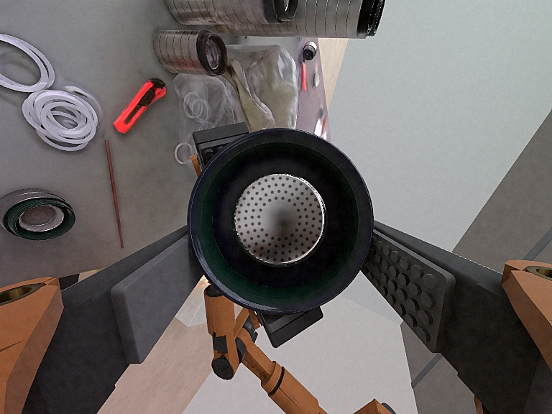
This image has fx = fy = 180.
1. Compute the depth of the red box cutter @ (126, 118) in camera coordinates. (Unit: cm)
35.1 centimeters or so.
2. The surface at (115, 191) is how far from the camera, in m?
The camera is 0.374 meters from the surface at (115, 191).
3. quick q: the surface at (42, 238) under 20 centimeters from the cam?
no
